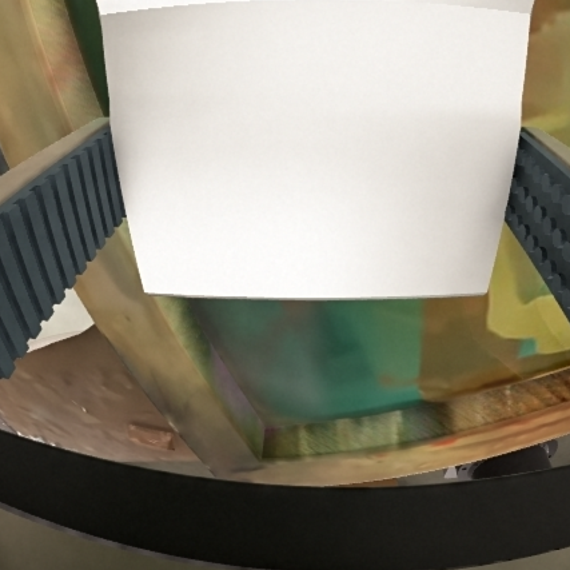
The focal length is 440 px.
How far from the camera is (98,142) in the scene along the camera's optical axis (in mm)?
74

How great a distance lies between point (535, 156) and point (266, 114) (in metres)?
0.050

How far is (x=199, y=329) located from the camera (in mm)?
195

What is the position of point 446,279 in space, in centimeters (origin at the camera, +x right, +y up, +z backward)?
(3.5, 0.0, -9.2)

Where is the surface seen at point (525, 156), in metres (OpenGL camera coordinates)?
(0.045, 0.023, -0.071)

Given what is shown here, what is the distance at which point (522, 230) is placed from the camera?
0.241ft

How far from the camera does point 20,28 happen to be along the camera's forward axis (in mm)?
102

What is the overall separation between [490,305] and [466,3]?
144 mm

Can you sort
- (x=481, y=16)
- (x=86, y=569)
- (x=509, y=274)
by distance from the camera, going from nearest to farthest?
(x=86, y=569) < (x=481, y=16) < (x=509, y=274)

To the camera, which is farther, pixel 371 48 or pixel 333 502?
pixel 371 48

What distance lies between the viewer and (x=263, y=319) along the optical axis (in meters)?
0.192

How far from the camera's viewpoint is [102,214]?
0.079m

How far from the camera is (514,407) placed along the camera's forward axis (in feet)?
0.652

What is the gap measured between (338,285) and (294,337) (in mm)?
105

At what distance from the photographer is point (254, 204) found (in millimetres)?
84

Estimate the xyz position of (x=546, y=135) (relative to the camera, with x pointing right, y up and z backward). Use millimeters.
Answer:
(51, 27, -71)

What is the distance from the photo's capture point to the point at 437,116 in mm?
71

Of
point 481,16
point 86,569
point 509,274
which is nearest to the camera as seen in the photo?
point 86,569

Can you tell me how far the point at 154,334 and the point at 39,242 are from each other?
0.118 metres

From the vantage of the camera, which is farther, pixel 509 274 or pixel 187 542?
pixel 509 274

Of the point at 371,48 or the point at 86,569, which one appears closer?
the point at 86,569

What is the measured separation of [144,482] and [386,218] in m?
0.072

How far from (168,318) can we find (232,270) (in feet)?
0.280
